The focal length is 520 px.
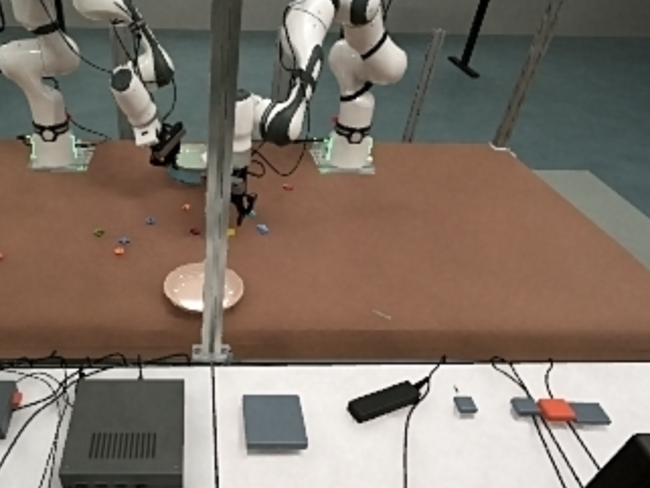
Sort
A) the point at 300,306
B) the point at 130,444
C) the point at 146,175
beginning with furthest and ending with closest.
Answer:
1. the point at 146,175
2. the point at 300,306
3. the point at 130,444

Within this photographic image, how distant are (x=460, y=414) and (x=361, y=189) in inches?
37.53

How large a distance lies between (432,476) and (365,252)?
2.357 feet

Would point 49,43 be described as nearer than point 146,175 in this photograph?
Yes

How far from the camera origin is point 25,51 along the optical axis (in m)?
1.531

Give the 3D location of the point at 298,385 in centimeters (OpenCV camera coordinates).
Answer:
(-6.0, 30.2, 109.3)

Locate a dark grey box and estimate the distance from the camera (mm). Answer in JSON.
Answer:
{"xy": [108, 434], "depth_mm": 836}

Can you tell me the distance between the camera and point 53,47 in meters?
1.563

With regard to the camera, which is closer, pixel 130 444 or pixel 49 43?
pixel 130 444

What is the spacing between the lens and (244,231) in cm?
155.8

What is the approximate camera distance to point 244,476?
2.885 ft

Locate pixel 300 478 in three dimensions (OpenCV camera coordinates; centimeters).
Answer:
(-4.4, 42.2, 90.2)

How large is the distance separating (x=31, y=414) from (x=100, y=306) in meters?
0.337

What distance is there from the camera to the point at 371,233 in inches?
65.04

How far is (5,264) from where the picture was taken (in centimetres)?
124.4

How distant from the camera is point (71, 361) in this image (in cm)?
102.6

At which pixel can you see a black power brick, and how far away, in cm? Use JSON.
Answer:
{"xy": [383, 405], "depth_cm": 105.3}

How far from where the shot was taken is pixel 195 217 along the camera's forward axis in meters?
1.585

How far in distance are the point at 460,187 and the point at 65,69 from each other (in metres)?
1.372
